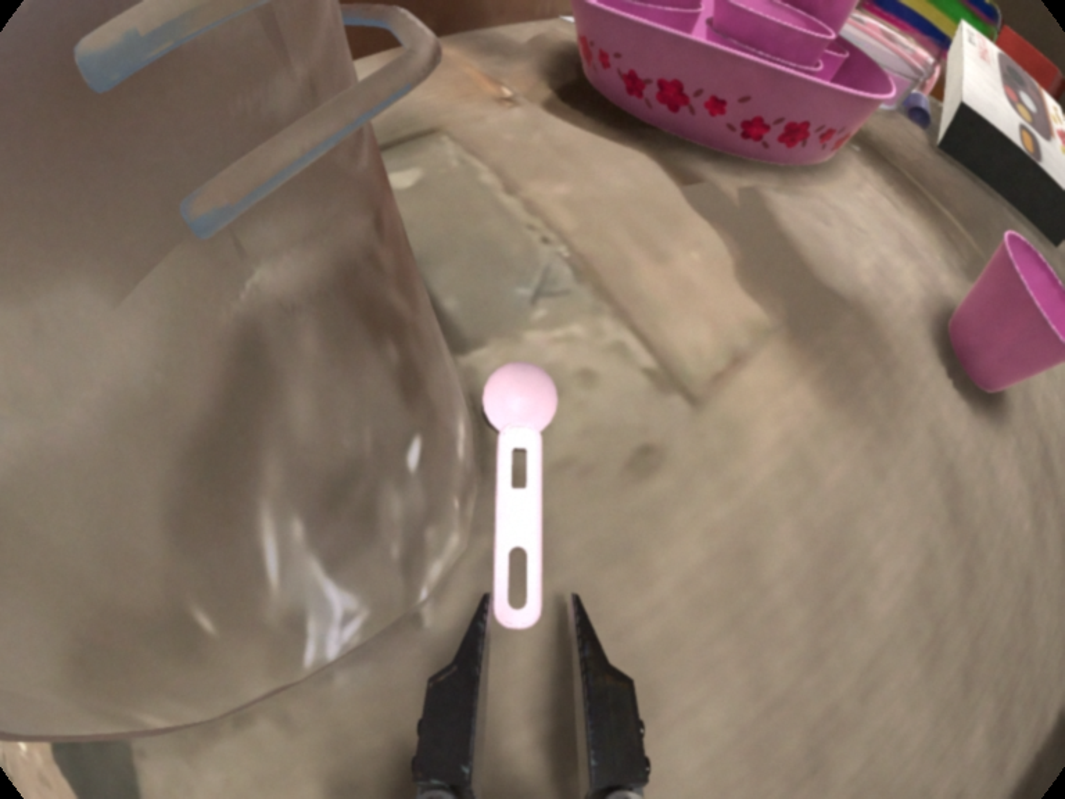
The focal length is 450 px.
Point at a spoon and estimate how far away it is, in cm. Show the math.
Position in the image: (517, 419)
Edge pixels: (520, 362), (520, 629)
Apparent size = 629 - 362 = 267 px
Actual size ≈ 9.0 cm
Distance = focal length × actual size / apparent size = 450 × 9.0 / 267 = 15.2 cm
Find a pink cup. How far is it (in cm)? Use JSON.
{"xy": [775, 29], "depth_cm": 15.6}
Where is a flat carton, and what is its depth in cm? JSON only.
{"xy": [958, 142], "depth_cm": 26.7}
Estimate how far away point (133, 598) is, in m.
0.047
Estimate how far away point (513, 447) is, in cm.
15.0
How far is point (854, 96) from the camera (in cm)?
16.3
